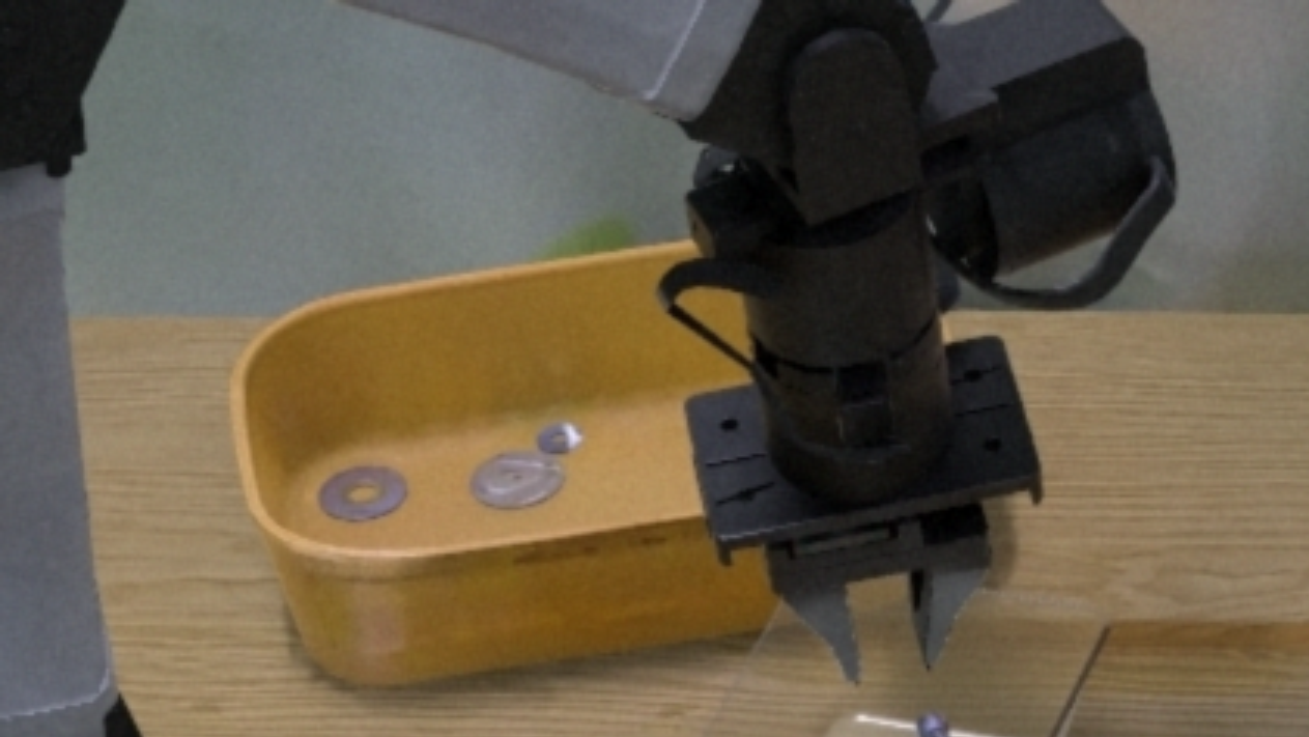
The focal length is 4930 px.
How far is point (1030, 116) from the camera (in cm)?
141.6
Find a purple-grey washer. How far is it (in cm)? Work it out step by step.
Position in the image: (383, 477)
Opposite edges: (317, 494), (407, 494)
Apparent size = 407 - 317 = 90 px
True size ≈ 3.2 cm
Depth = focal length · true size / apparent size = 4930 · 3.2 / 90 = 175.3 cm
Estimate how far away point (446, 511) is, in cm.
173.7
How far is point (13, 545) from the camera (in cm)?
135.0
